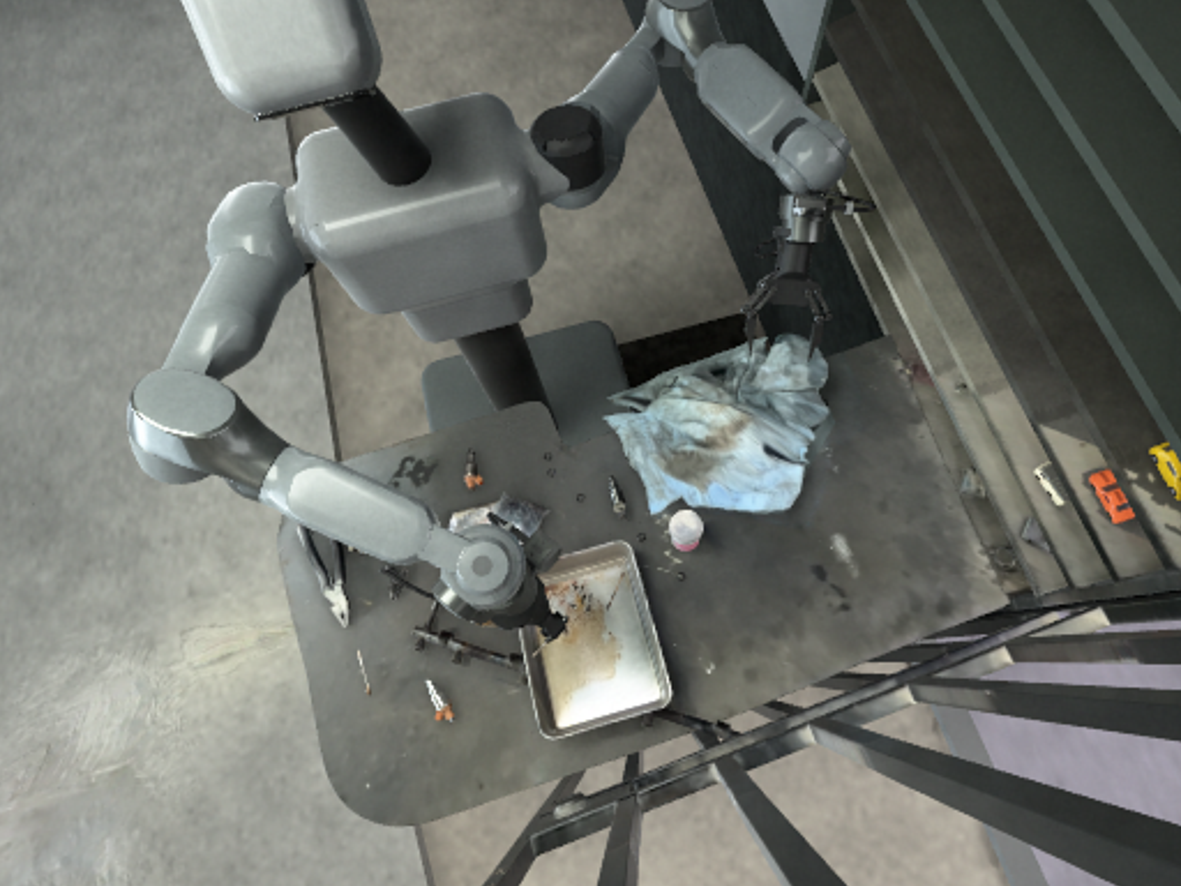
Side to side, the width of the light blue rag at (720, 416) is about 0.3 m.
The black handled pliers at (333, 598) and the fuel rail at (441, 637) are 0.2 m apart.
